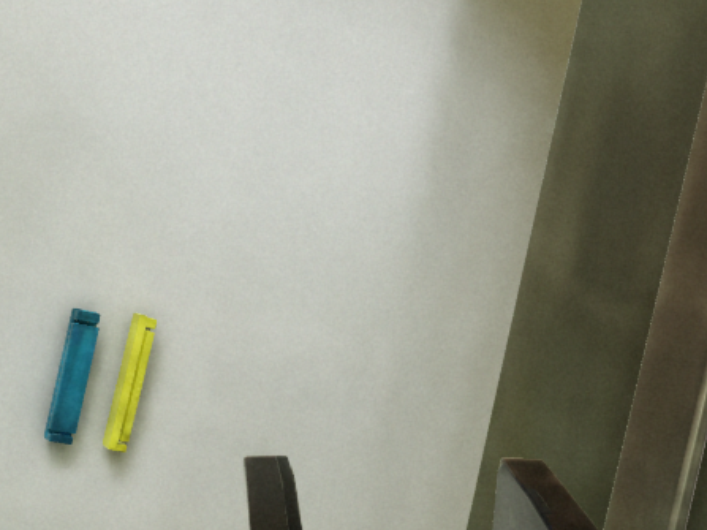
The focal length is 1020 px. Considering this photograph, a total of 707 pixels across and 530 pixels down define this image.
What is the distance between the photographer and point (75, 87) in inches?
18.20

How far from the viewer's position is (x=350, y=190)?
53.8 centimetres

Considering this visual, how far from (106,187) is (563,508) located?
36.1 centimetres

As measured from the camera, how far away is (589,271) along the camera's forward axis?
314 mm

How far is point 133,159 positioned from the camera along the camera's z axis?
477 mm

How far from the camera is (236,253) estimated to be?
506 millimetres

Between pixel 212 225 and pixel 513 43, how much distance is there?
8.07 inches

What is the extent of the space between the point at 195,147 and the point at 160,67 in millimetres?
41

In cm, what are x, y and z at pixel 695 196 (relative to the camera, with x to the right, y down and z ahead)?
(7.7, -1.5, 25.0)

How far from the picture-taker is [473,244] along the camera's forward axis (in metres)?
0.580

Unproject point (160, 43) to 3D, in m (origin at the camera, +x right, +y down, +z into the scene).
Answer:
(-0.091, -0.104, 0.483)

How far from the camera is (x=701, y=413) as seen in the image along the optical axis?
0.233 metres

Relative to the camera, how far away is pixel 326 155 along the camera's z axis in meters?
0.531
